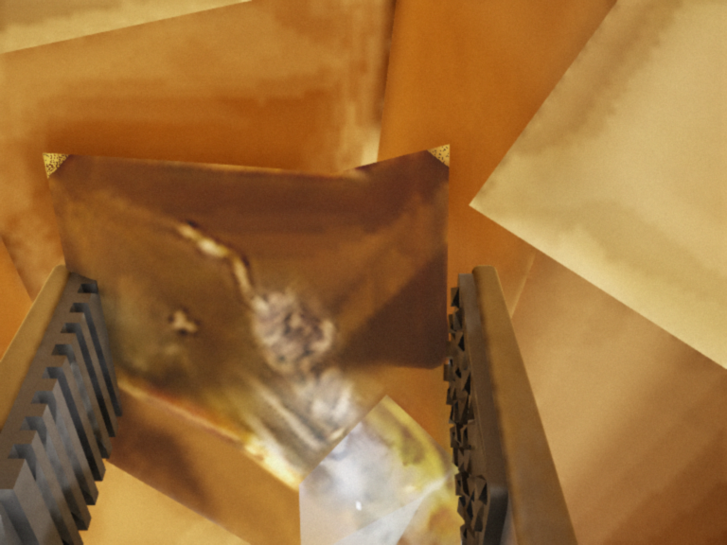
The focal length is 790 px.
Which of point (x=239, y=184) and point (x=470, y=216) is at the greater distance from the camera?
Point (x=470, y=216).
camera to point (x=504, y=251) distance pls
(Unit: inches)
Roughly 5 inches.
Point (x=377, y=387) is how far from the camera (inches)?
Roughly 5 inches.
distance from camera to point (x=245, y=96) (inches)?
Roughly 5 inches.
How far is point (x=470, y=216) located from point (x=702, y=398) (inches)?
Roughly 2 inches.
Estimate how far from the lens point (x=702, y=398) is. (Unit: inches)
Roughly 5 inches.
